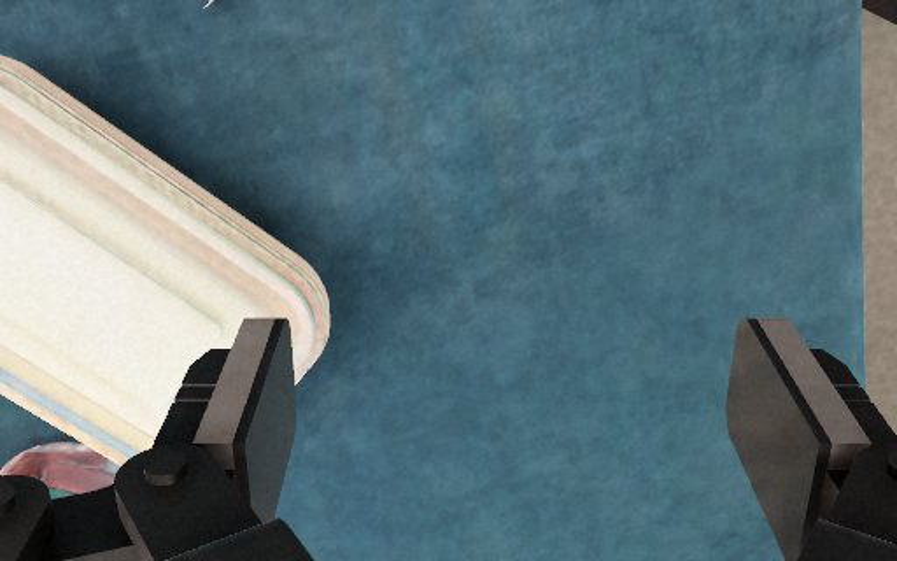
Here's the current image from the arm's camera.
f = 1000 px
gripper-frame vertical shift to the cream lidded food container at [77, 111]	2.2cm down
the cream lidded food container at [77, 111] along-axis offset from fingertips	22.4cm
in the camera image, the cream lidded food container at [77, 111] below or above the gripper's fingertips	Above
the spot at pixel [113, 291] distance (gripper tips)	27.5cm
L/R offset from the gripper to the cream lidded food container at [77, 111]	15.0cm left
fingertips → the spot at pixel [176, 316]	26.7cm
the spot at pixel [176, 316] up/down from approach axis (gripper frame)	10.4cm down
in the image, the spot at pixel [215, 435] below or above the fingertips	Below
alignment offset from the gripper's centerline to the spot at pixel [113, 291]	14.5cm left / 9.3cm down
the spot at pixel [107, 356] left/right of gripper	Left
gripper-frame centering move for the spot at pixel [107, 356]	15.1cm left / 12.3cm down
